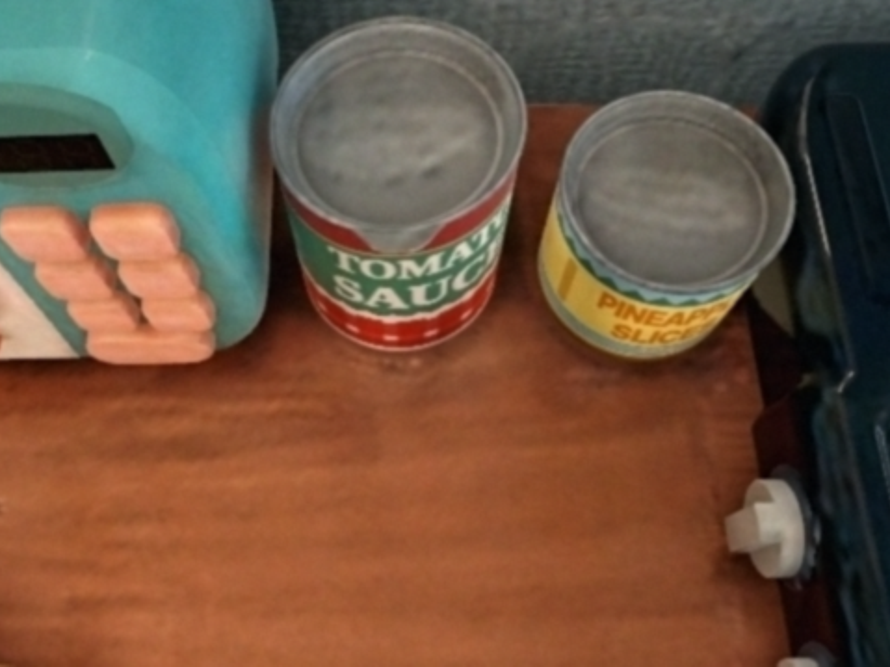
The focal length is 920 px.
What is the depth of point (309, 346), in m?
0.301
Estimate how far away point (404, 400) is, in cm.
29.4
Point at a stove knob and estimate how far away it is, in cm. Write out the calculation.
Pixel: (779, 510)
Edge pixels: (764, 479), (764, 575)
Size in the image = 575 - 479 = 96 px
Physical size ≈ 2.7 cm
Depth = focal length × physical size / size in the image = 920 × 2.7 / 96 = 25.9 cm
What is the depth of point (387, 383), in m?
0.296
